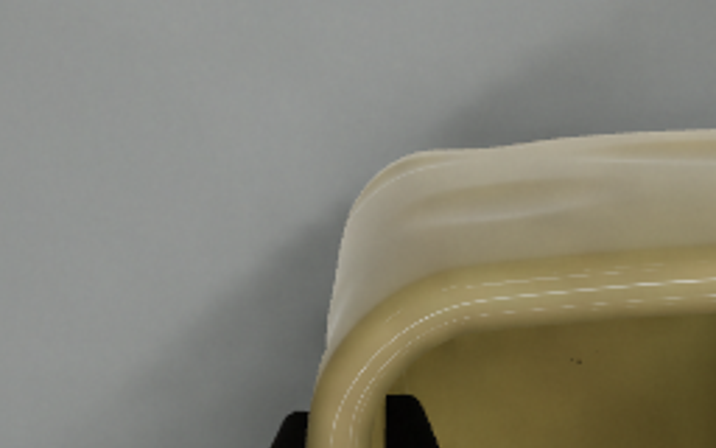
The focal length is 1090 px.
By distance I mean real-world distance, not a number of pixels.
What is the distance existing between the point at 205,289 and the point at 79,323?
1.11 inches

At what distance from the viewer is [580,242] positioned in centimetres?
8.9

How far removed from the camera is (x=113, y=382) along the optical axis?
23.8 centimetres

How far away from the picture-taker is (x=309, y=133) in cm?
22.8

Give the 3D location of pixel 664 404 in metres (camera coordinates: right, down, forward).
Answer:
(0.054, 0.032, 0.193)

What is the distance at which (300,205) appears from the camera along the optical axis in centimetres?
23.1

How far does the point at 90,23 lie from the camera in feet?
0.735

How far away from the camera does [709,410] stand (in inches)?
7.59

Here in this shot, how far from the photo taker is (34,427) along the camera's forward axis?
0.240 meters

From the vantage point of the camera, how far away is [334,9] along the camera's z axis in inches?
8.80

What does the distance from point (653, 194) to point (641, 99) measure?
12.8 centimetres

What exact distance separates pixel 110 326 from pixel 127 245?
0.018m

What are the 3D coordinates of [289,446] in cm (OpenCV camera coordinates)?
(-0.7, 2.1, 10.4)

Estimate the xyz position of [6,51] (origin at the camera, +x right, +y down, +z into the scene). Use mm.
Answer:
(-72, -35, 225)

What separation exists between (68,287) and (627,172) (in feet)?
0.484

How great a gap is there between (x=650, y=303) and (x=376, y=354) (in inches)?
0.85

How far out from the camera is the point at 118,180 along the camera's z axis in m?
0.230
